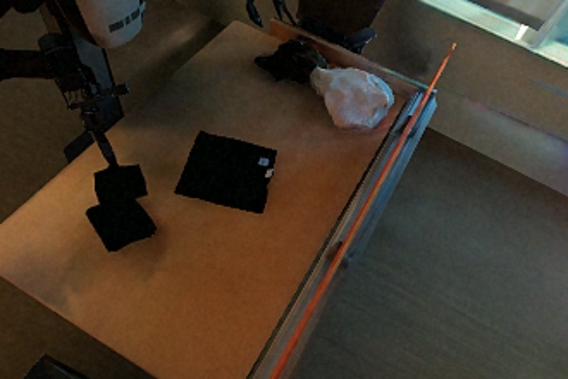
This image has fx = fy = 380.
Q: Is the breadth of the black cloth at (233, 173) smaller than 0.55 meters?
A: yes
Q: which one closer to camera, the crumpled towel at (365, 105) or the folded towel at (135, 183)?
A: folded towel
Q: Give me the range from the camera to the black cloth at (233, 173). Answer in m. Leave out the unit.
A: 1.39
